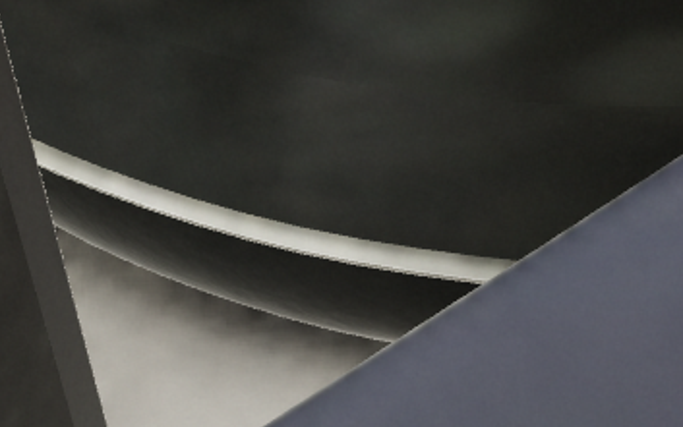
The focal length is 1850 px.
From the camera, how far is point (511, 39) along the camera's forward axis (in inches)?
8.81

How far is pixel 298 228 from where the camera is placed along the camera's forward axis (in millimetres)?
238

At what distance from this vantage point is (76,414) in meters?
0.202

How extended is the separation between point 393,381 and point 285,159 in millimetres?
130

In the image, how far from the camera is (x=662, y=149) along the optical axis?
0.220 metres

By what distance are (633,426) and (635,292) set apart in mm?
10

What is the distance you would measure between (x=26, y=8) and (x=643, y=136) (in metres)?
0.083

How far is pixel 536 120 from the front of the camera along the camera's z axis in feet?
0.727

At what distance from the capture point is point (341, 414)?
0.102m

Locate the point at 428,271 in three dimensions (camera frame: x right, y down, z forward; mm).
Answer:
(11, 7, 234)

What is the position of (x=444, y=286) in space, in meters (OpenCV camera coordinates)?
(0.013, 0.009, 0.238)

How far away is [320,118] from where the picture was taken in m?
0.228

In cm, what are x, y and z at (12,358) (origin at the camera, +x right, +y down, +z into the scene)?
(-3.4, 1.5, 18.8)

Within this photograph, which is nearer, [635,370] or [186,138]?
[635,370]

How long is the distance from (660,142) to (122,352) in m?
0.088

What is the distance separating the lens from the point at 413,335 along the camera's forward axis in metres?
0.106

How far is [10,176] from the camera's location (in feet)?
0.586

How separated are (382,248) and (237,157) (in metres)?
0.022
